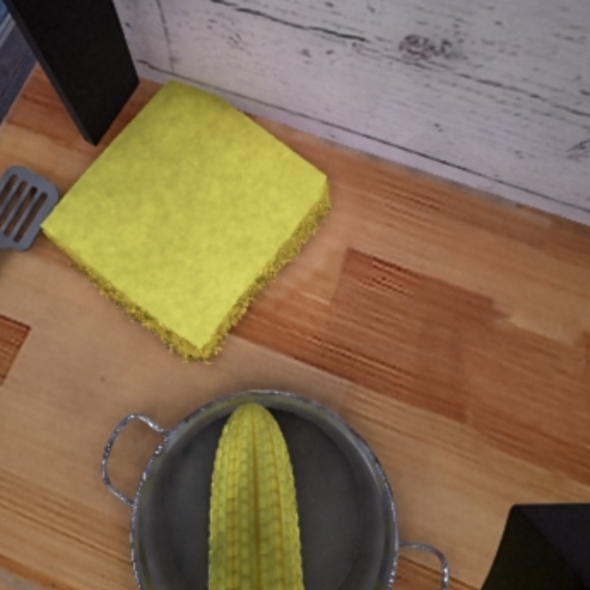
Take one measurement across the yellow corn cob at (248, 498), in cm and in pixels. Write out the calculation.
Actual size ≈ 3.2 cm
Endpoints: (210, 498), (295, 498)
Size in the image = 295 - 210 = 85 px
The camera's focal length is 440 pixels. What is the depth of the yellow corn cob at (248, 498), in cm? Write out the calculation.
Depth = focal length × actual size / size in the image = 440 × 3.2 / 85 = 16.6 cm
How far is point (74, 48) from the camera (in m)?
0.177
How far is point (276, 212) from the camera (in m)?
0.214
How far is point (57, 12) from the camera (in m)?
0.159
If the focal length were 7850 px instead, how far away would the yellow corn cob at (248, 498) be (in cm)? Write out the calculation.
Depth = focal length × actual size / size in the image = 7850 × 3.2 / 85 = 295.5 cm
